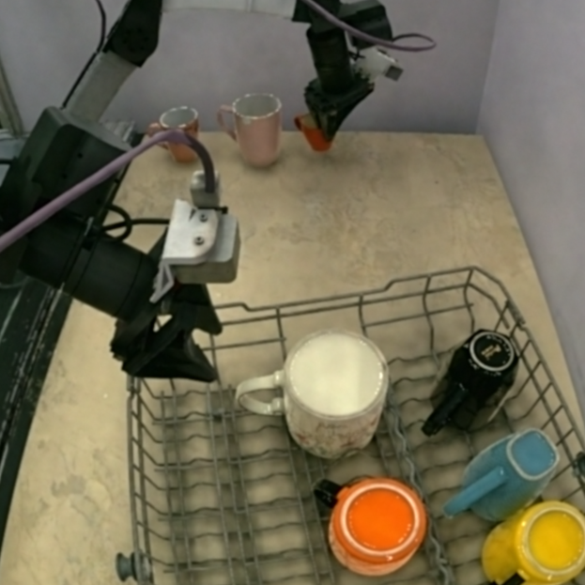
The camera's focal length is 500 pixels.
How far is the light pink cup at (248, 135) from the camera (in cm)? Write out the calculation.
Real span ≈ 12.5 cm
Edge pixels: (248, 95), (248, 164)
Apparent span = 164 - 95 = 69 px
Distance from the camera = focal length * real span / apparent span = 500 * 12.5 / 69 = 90.6 cm
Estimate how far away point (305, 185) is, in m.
0.854
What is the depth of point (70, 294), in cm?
32.3
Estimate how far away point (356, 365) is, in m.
0.473
